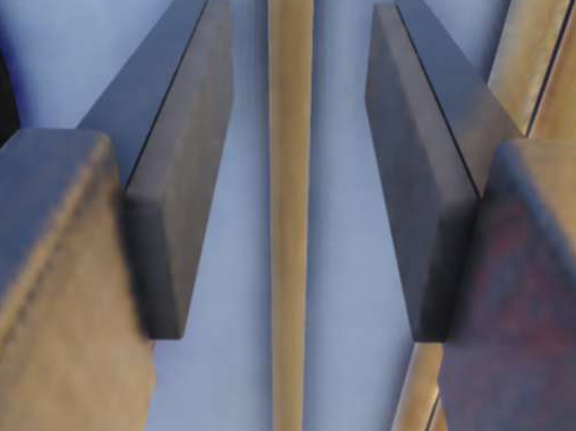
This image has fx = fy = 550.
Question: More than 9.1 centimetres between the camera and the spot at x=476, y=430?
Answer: No

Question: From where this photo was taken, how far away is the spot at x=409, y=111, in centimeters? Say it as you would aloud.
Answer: Six centimetres

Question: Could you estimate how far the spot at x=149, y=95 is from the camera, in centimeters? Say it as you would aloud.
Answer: Five centimetres

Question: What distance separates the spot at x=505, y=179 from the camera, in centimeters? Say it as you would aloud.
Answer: Four centimetres

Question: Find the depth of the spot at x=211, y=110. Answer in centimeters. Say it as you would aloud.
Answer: Seven centimetres

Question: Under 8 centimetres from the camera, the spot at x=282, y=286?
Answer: No

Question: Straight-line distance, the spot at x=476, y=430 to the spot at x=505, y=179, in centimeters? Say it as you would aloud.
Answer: Two centimetres

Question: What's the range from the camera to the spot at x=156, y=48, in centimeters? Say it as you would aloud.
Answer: Six centimetres

